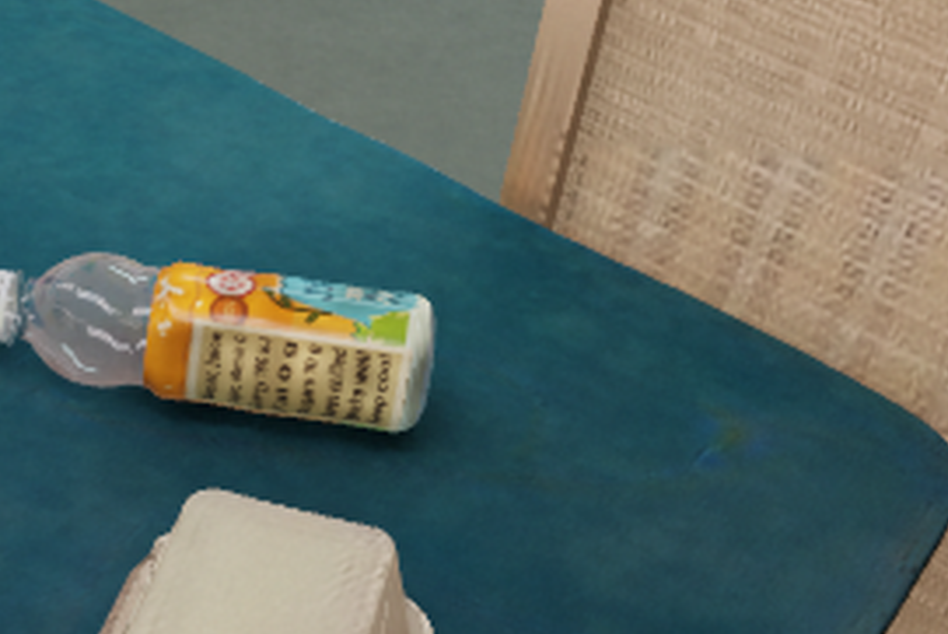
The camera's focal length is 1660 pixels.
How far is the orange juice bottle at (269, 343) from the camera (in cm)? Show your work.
Real size ~ 18.7 cm
Edge pixels: (7, 307), (433, 366)
Size in pixels = sqrt((433 - 7)**2 + (366 - 307)**2) = 430 px
Depth = focal length * real size / size in pixels = 1660 * 18.7 / 430 = 72.2 cm
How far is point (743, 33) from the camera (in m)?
0.839
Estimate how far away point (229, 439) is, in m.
0.718
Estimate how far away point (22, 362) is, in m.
0.731
